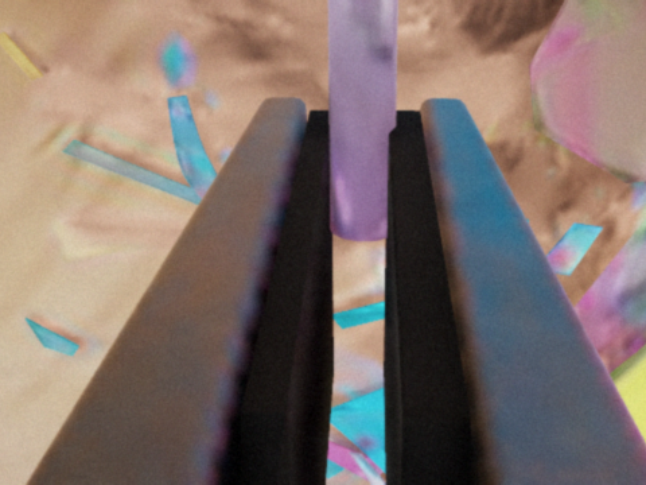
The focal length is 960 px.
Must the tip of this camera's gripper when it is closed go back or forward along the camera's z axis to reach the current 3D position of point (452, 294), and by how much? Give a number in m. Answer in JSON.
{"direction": "back", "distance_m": 0.042}

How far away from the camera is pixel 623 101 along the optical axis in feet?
0.521

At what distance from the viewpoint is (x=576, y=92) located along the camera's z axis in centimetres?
15.9

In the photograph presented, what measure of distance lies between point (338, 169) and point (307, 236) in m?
0.023

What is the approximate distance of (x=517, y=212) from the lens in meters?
0.062

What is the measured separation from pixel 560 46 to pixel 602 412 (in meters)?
0.125

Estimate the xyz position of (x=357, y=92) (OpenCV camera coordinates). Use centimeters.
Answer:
(0.3, -1.3, 8.0)

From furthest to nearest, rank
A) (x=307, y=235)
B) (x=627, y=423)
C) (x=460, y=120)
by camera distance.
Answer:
(x=460, y=120), (x=307, y=235), (x=627, y=423)

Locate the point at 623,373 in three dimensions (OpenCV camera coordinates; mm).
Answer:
(49, 21, 154)

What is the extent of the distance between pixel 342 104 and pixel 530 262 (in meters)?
0.031

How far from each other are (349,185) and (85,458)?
0.159ft

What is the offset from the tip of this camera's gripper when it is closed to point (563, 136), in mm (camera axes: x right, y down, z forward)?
(37, -19, 68)

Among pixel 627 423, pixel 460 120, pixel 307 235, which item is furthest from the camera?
pixel 460 120

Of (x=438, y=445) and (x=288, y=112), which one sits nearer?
(x=438, y=445)

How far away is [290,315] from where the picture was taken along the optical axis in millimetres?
51

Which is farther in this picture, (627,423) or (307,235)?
(307,235)

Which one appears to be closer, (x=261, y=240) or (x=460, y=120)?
(x=261, y=240)

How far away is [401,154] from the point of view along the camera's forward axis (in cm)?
7.6

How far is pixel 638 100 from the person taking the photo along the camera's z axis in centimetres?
15.8

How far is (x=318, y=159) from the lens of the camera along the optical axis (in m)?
0.075

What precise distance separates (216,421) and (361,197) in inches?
1.75

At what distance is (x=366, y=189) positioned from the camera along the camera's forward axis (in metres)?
0.083

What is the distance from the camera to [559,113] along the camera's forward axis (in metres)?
0.160

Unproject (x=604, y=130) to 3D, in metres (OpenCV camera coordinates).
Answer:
(0.048, -0.019, 0.161)

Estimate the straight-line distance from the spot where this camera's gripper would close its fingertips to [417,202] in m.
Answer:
0.029

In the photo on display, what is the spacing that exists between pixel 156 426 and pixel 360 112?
0.046 meters
